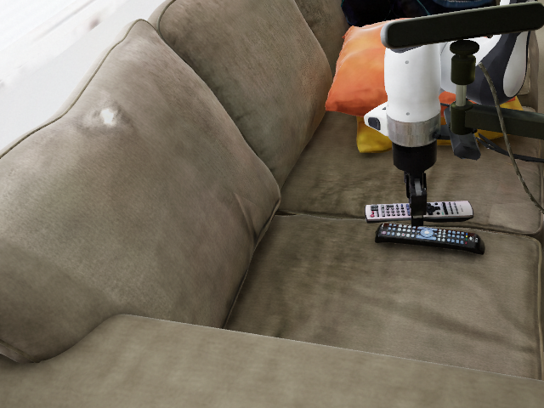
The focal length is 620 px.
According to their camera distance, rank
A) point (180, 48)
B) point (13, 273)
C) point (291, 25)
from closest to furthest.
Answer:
point (13, 273) < point (180, 48) < point (291, 25)

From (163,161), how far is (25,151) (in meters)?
0.22

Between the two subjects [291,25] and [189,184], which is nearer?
[189,184]

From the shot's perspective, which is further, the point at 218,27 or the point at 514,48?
the point at 218,27

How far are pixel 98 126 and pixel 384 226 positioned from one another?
61.4 centimetres

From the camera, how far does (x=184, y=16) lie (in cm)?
129.8

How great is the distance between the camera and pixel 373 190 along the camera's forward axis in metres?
1.42

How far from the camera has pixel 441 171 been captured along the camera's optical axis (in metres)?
1.45

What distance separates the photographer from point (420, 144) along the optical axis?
3.298 ft

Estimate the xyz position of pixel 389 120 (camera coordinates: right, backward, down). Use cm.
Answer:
(19.1, -100.9, -13.6)

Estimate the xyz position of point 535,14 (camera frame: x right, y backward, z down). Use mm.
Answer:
(282, -665, -204)

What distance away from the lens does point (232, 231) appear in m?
1.12

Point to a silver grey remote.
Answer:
(456,211)

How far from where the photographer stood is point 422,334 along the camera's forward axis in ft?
3.55

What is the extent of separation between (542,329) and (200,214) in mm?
634

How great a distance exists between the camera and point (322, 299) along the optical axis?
1.17m

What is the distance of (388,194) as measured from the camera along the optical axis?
1.41m

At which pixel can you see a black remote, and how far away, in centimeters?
(441, 240), 122.9 centimeters

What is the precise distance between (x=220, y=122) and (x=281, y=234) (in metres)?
0.28
